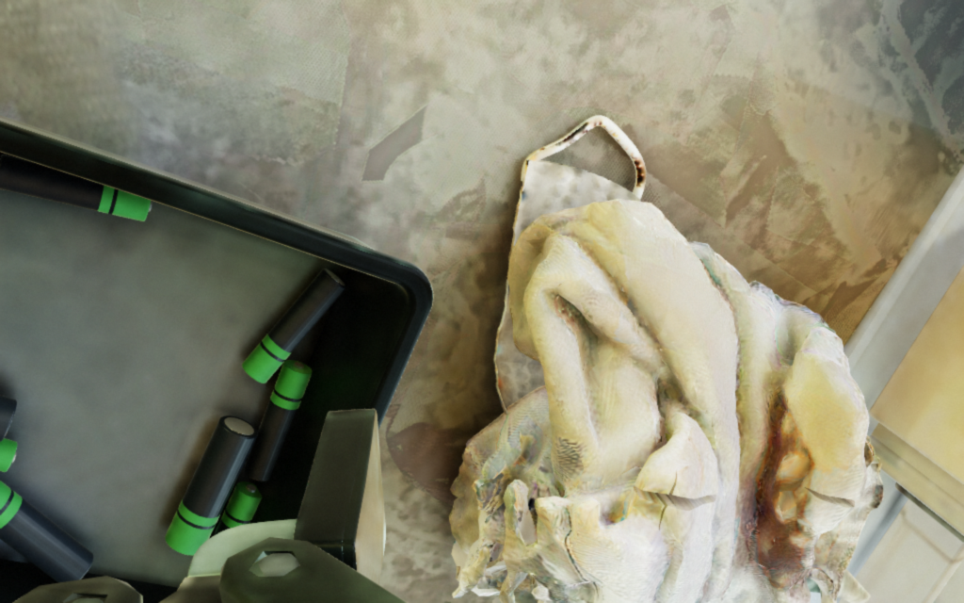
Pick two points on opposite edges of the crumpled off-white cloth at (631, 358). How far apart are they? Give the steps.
Actual size ≈ 12.5 cm
Endpoints: (493, 358), (847, 358)
Apparent size = 847 − 493 = 354 px
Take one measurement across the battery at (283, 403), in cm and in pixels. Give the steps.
Actual size ≈ 4.5 cm
Endpoints: (254, 479), (300, 361)
Apparent size = √((300 − 254)² + (479 − 361)²) = 127 px
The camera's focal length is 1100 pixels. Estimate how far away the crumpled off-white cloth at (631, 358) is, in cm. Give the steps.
Distance = focal length × actual size ÷ apparent size = 1100 × 12.5 ÷ 354 = 38.8 cm
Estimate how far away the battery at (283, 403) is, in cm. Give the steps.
Distance = focal length × actual size ÷ apparent size = 1100 × 4.5 ÷ 127 = 39.0 cm
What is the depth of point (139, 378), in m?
0.37
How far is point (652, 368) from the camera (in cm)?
36.3
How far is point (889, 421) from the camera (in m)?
0.54
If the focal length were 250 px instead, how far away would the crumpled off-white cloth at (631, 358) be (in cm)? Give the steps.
Distance = focal length × actual size ÷ apparent size = 250 × 12.5 ÷ 354 = 8.8 cm
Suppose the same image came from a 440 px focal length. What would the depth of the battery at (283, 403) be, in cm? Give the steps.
Distance = focal length × actual size ÷ apparent size = 440 × 4.5 ÷ 127 = 15.6 cm
